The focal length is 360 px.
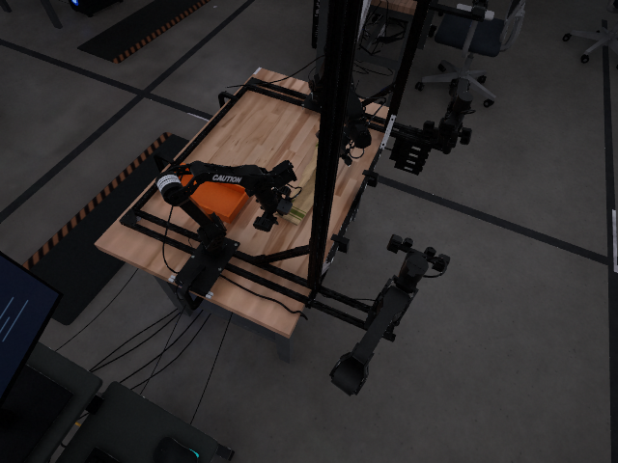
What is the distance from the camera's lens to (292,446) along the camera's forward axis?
1.68m

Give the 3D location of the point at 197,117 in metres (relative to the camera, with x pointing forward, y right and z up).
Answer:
(2.915, -0.905, 0.928)

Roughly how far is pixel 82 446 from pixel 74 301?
134.8 cm

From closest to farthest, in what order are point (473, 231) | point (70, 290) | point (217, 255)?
point (217, 255) < point (70, 290) < point (473, 231)

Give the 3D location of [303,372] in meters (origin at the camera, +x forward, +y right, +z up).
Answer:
(1.862, -0.028, -0.733)

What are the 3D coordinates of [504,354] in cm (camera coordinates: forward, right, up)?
(196.0, 106.7, -67.2)

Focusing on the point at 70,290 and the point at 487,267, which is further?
the point at 487,267

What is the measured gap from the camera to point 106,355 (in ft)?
6.13

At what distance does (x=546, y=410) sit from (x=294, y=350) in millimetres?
1303

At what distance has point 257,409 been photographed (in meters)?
1.76

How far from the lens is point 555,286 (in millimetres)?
2203

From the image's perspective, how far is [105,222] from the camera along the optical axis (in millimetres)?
2307

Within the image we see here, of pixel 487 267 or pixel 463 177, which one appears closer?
pixel 487 267

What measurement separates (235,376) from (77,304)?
3.224 feet

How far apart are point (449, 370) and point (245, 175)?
1.56 m

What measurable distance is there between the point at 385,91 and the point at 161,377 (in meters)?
1.73

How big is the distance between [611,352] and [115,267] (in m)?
2.87

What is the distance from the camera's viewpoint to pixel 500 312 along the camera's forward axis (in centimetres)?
209.6

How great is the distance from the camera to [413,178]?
2.65 metres

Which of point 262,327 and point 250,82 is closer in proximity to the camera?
point 262,327

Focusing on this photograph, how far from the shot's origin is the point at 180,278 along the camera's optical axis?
46.93 inches

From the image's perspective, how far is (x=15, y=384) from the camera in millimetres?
881

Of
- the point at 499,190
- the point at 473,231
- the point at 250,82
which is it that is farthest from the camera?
the point at 499,190
